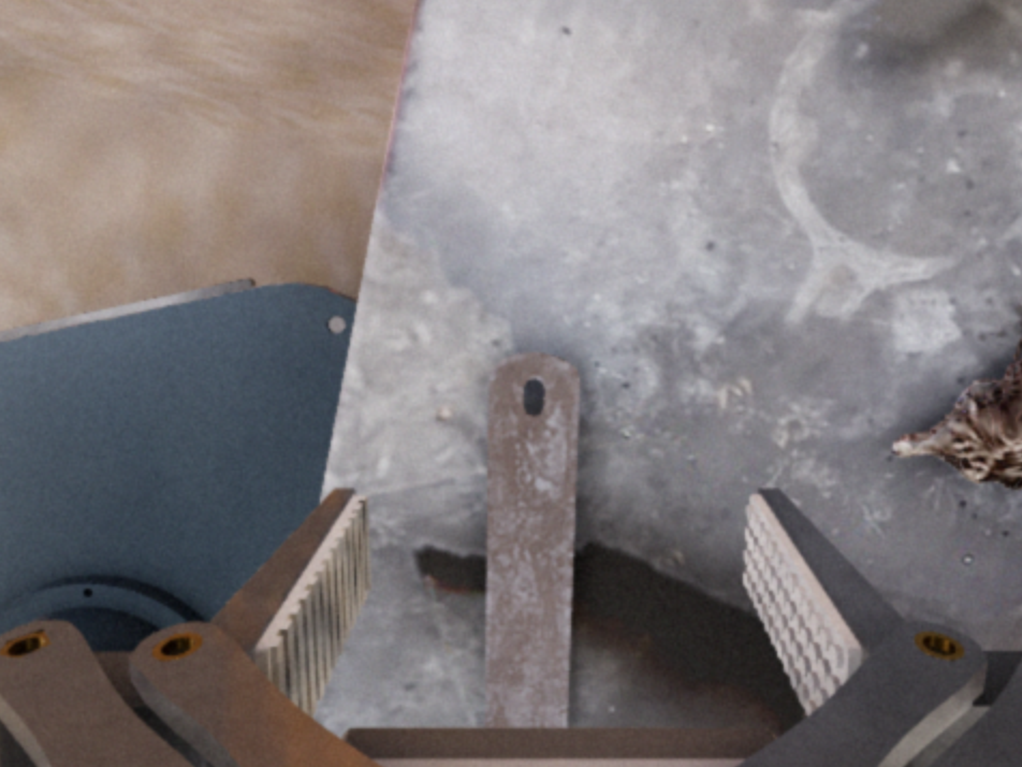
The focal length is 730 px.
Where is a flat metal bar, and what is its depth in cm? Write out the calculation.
Location: (520, 499)
Opposite edges: (487, 540), (572, 540)
Span in the image = 572 - 487 = 85 px
True span ~ 2.4 cm
Depth = focal length * true span / span in the image = 730 * 2.4 / 85 = 20.6 cm
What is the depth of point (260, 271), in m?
0.729
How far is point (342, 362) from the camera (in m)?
0.488
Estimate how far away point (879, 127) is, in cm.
19.3
